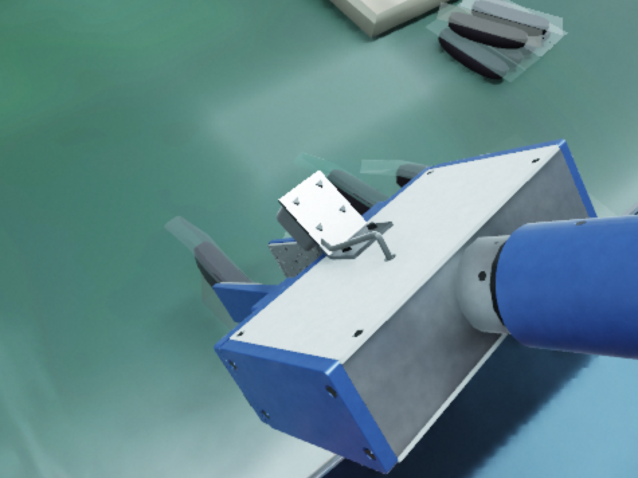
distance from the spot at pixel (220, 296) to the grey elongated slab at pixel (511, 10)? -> about 19.7 inches
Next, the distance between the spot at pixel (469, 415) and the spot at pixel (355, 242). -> about 43.2 inches
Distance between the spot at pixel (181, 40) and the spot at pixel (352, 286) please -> about 18.7 inches
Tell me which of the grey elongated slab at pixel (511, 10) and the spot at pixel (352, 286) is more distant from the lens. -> the grey elongated slab at pixel (511, 10)
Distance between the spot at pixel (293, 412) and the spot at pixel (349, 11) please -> about 21.3 inches
